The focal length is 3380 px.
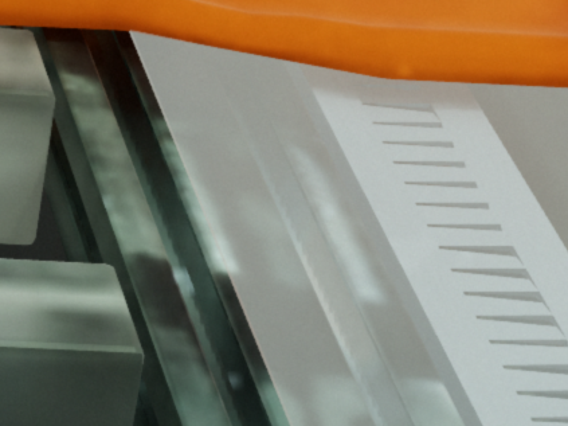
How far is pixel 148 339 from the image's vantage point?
0.69 m

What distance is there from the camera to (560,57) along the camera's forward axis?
2.730 ft

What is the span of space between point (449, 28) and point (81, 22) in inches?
3.58

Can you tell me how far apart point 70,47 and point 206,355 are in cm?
13.8

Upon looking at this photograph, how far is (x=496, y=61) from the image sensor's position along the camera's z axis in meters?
0.83

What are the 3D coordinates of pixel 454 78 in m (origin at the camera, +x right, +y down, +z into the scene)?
(0.041, -0.033, 0.824)

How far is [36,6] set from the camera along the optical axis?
32.19 inches

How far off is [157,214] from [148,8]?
7.9cm

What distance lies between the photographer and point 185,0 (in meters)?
0.83

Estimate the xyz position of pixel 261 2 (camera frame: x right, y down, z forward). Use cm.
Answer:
(-0.6, -5.2, 84.1)

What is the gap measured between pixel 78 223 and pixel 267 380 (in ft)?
0.36

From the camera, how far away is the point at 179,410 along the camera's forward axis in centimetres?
66.4

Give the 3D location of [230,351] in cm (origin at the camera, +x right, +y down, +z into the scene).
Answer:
(-1.1, 2.9, 70.6)

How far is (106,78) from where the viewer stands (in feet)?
2.72

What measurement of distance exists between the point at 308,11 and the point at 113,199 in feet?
0.37

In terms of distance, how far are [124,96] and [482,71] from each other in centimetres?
8.8

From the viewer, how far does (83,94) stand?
79.5 centimetres

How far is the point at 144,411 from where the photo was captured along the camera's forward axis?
2.298ft
